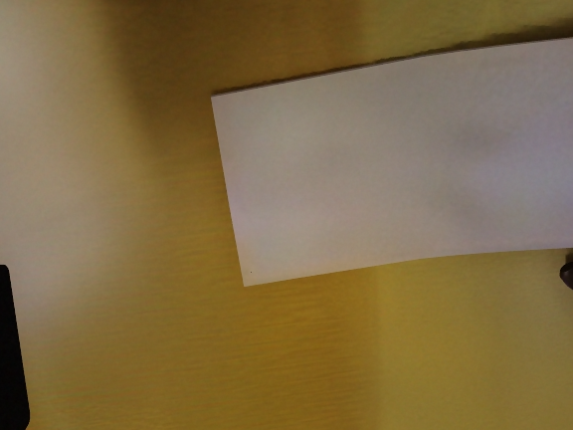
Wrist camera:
As the crow flies, the spot at pixel (245,274) to the white paper rectangle at (438,138) is 1.5 inches.
As the crow flies, the spot at pixel (552,181) to the spot at pixel (306,170) is 1.5 inches.
As the crow flies, the spot at pixel (437,118) to the spot at pixel (505,154) is 0.5 inches.
Seen from the camera, the white paper rectangle at (438,138) lies at a depth of 4.7 inches.
The camera's distance to the spot at pixel (306,170) comes out to 4.8 inches.
Along the camera's viewing axis, the spot at pixel (552,181) is 4.8 inches out.
